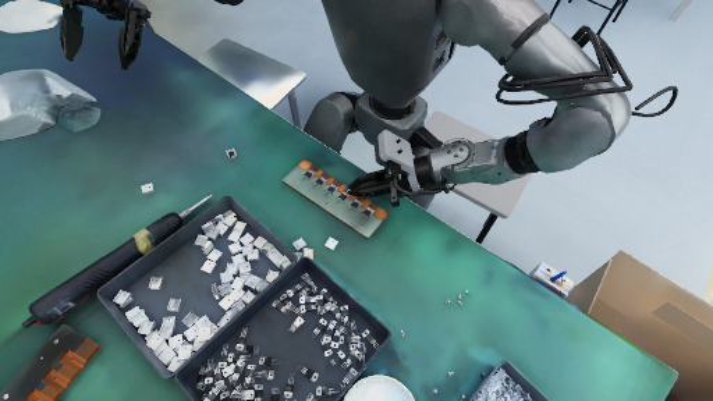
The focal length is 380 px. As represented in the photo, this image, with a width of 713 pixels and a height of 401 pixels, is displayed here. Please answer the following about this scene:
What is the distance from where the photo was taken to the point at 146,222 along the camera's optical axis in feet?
2.01

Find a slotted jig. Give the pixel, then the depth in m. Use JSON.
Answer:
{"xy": [53, 375], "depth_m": 0.481}

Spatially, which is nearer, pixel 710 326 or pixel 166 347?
pixel 166 347

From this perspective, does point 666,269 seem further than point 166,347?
Yes

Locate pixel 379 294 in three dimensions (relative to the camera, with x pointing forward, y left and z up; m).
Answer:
(0.564, -0.034, -0.138)

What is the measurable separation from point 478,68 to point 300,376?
6.360ft

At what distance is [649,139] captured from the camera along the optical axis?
5.927 ft

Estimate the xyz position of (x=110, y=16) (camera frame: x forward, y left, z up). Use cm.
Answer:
(55.5, 35.4, 26.6)

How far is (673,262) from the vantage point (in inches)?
57.13

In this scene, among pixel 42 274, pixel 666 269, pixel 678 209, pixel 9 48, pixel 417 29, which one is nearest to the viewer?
pixel 417 29

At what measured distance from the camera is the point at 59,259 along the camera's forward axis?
1.871ft

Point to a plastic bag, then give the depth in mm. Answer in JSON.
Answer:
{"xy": [25, 96], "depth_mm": 725}

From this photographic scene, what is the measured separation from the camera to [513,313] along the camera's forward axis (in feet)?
1.83

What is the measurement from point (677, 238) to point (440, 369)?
152.4cm

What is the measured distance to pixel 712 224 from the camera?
1555mm

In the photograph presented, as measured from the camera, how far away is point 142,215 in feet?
2.03

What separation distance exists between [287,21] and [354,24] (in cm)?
188.1

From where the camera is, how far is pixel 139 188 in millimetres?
646

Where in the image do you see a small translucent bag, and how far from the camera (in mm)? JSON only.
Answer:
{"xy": [80, 114], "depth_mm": 715}

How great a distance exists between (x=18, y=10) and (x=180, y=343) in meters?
0.91

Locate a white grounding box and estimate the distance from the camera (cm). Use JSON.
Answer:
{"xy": [545, 279], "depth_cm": 57.9}
